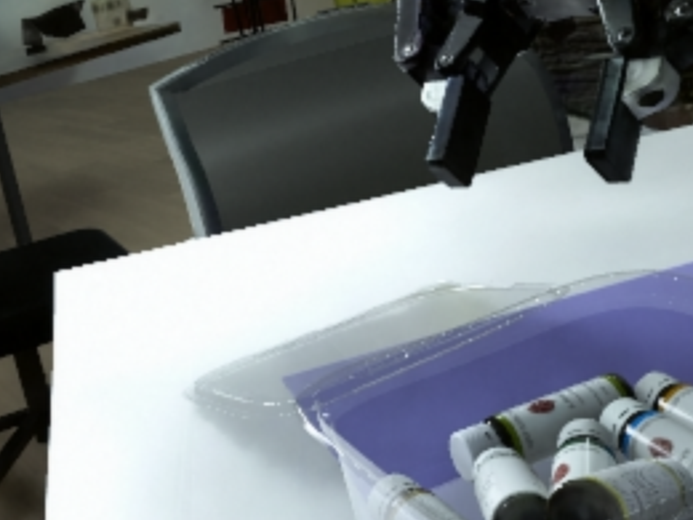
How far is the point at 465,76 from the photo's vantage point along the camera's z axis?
0.394 m

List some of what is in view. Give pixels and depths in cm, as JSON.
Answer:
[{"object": "office chair", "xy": [6, 318], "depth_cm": 173.0}]

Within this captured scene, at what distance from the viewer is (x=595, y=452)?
15.94 inches

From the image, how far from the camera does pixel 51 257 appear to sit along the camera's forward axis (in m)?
2.020

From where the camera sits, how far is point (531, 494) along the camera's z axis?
34.7cm

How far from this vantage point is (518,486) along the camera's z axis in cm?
35.7

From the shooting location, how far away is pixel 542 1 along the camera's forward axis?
396 mm

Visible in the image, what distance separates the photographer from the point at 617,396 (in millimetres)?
448
